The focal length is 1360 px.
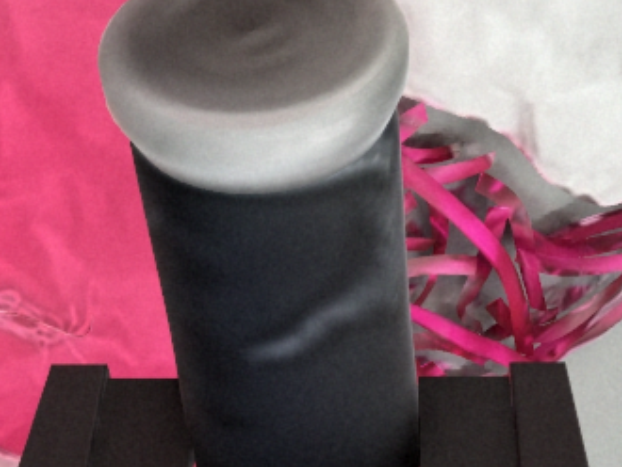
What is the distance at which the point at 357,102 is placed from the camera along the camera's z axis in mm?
80

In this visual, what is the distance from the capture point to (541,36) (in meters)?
0.311

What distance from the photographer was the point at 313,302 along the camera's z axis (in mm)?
90

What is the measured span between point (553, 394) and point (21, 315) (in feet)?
0.773

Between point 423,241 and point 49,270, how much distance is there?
4.41 inches

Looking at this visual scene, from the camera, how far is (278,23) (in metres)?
0.085

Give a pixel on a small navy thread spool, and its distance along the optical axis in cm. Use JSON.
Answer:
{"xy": [302, 326], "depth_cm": 9.1}

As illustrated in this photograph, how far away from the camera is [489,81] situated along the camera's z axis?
32.0 centimetres

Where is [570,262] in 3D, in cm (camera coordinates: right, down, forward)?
(8.2, 0.9, 42.5)

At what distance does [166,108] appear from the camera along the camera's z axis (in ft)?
0.262

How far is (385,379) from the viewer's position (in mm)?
100

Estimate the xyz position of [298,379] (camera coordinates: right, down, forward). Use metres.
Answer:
(-0.001, 0.010, 0.095)

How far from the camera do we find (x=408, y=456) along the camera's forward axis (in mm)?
110

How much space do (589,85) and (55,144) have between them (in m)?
0.129

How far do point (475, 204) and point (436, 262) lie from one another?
2.5 cm
